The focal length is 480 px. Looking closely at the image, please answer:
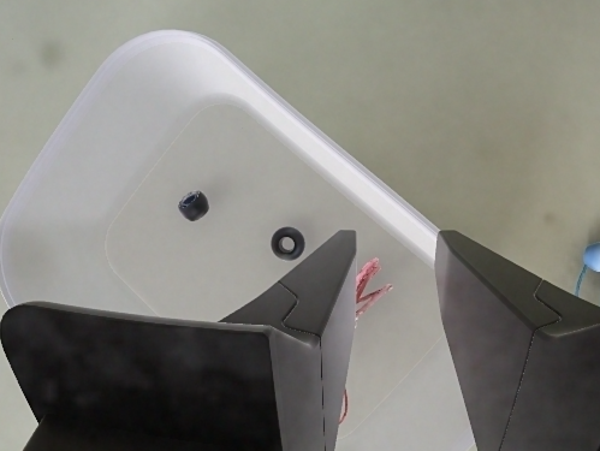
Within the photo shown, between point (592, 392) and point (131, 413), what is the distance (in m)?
0.048

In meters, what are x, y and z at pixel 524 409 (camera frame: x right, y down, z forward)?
(0.031, 0.027, 0.061)

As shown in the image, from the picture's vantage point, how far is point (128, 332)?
39 millimetres

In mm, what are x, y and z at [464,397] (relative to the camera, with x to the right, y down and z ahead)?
(31, 34, 87)

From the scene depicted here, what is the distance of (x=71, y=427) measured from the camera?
0.149 feet

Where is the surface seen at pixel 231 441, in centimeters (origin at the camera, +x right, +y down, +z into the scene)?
(-0.7, 2.1, 4.4)

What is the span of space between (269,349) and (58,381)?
0.078 ft

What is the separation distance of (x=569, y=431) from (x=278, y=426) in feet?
0.114

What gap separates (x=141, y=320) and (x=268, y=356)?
0.011 meters

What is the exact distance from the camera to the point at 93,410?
45 mm

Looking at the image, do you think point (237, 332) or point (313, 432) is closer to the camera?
point (237, 332)

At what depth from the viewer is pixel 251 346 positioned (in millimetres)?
38

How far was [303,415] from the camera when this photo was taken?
2.11 inches

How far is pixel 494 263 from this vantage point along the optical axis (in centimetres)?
8.3

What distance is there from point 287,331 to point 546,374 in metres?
0.034

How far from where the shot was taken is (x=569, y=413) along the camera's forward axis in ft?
0.160

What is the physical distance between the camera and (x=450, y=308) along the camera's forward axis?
0.094 metres

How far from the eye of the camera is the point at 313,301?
0.234 feet
